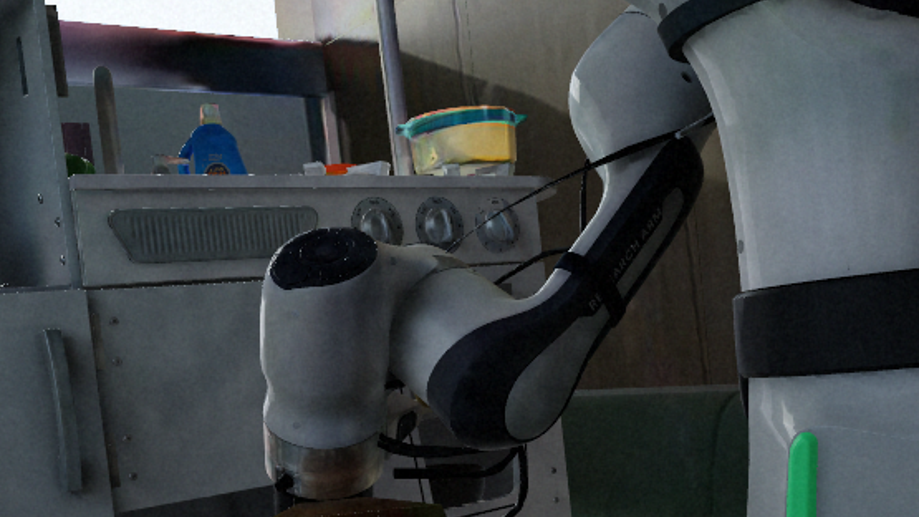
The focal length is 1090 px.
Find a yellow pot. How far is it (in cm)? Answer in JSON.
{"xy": [472, 149], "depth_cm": 118.8}
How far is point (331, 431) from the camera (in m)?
0.74
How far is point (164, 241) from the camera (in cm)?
91.2
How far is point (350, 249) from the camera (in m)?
0.70
